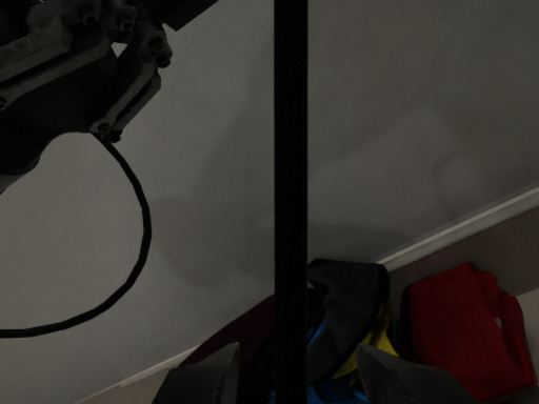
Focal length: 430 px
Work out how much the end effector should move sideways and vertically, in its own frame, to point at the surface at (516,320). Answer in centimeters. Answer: right: 22.6, down: 7.9
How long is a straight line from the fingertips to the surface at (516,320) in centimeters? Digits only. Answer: 36.6
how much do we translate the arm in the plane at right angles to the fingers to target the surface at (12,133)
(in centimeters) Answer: left: 10.3, up: 6.8
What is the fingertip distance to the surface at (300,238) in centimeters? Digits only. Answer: 3.4
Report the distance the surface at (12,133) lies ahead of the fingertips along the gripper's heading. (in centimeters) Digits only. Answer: 3.4
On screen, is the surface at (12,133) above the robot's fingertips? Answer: yes
